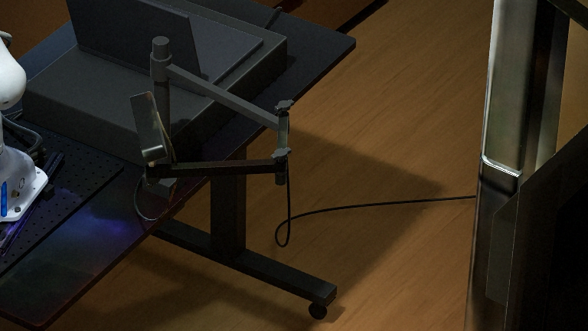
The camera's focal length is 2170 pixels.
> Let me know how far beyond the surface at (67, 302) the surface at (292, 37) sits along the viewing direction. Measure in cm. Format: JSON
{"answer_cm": 76}
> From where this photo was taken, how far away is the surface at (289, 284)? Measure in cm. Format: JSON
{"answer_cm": 532}
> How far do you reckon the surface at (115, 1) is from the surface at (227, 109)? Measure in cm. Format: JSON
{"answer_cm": 35}
